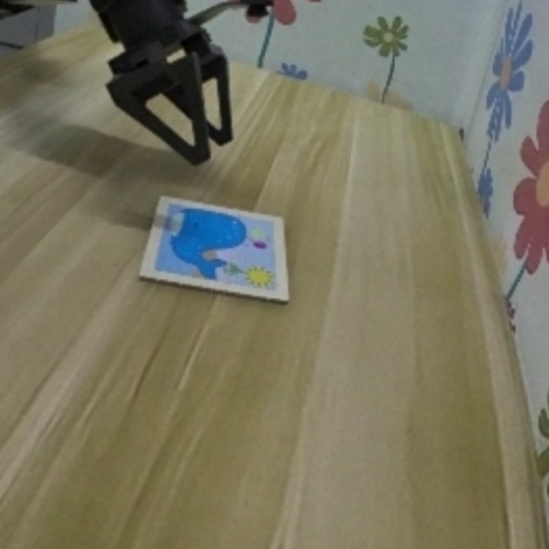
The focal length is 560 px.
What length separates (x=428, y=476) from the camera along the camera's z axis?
0.312m

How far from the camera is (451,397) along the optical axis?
1.208 feet

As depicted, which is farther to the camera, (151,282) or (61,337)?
(151,282)

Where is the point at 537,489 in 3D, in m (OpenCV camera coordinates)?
(0.168, 0.143, 0.315)

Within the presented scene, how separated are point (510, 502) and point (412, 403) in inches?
3.68

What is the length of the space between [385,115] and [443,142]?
0.097 meters

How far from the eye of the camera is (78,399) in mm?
298

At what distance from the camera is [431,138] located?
0.755 m

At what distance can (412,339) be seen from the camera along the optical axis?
1.339 ft

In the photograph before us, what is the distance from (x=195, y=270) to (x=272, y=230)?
0.092m

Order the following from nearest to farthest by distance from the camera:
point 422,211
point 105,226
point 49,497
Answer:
1. point 49,497
2. point 105,226
3. point 422,211

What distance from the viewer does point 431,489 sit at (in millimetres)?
305

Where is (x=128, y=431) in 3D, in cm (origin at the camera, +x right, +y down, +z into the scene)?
(-7.9, 8.8, 29.2)

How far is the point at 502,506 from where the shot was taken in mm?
302

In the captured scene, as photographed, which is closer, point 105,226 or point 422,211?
point 105,226

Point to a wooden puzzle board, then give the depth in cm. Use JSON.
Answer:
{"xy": [222, 287], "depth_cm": 39.7}

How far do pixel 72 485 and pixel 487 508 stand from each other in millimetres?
233

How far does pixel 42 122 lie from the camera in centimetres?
53.5
